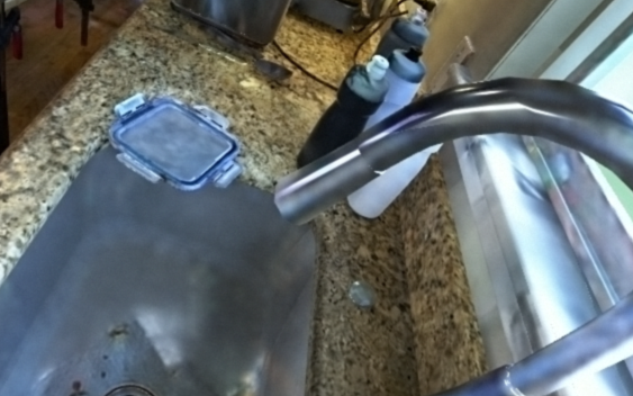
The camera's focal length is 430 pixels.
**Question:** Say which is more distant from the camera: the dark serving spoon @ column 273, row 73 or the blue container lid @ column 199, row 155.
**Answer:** The dark serving spoon.

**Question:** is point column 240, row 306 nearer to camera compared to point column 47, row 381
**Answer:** No.

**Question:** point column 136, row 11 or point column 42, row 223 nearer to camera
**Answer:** Point column 42, row 223.

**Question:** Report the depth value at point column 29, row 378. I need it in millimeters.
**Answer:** 554 mm.

